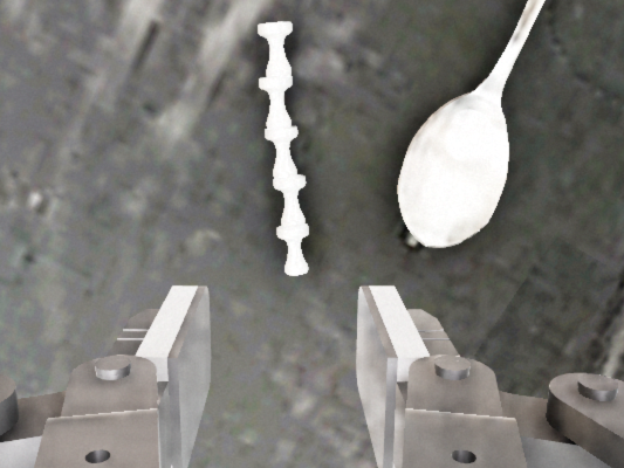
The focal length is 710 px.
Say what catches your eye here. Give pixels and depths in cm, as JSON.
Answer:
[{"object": "silver spoon", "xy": [451, 142], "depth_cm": 23.0}]

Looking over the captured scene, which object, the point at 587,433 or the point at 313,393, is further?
the point at 313,393

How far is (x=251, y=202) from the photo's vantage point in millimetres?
233

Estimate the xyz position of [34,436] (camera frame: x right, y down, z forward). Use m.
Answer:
(-0.036, 0.027, 0.092)

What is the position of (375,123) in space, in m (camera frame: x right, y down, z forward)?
(0.020, -0.035, 0.229)

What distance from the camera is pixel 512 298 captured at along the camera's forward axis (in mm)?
245

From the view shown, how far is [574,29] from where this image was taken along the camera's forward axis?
225mm

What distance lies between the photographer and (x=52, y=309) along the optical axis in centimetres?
23.9

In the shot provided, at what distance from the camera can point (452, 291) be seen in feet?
0.800

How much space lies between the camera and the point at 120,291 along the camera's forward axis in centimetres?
23.9

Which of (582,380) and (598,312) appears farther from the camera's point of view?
(598,312)

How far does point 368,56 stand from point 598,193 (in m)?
0.088

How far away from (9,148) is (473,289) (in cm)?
15.9

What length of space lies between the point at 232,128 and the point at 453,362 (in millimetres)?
143

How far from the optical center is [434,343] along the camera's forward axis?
12.4 centimetres

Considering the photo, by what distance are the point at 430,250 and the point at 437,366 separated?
14.2cm

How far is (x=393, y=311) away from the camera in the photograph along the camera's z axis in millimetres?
127

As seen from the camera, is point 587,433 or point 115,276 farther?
point 115,276
